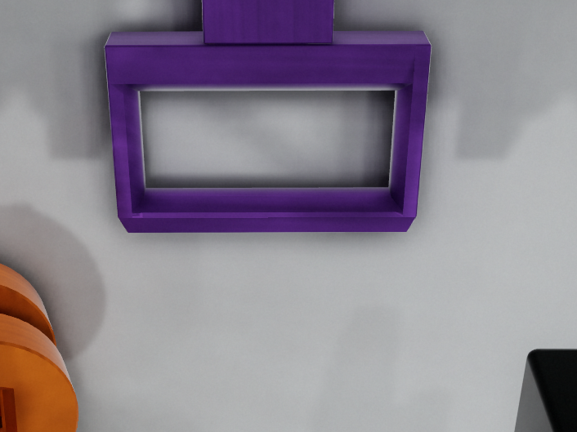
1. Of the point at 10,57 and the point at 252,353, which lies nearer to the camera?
the point at 10,57
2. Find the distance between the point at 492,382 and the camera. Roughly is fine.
roughly 15 cm
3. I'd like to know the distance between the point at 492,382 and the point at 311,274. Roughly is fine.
roughly 3 cm
